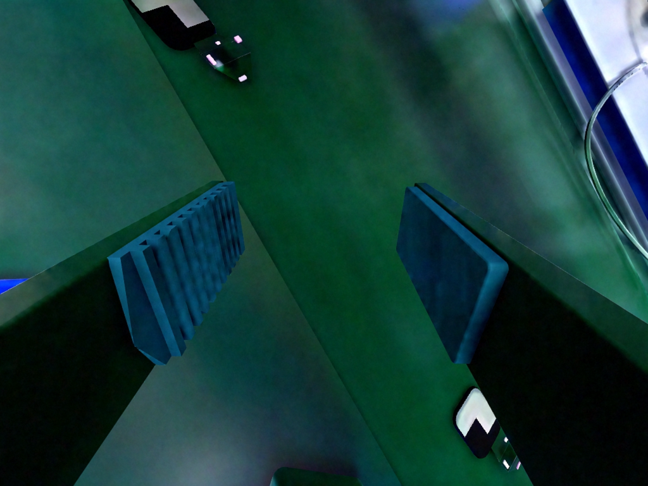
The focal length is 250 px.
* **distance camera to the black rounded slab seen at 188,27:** 160 millimetres
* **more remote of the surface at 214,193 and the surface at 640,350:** the surface at 214,193
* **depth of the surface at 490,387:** 42 millimetres
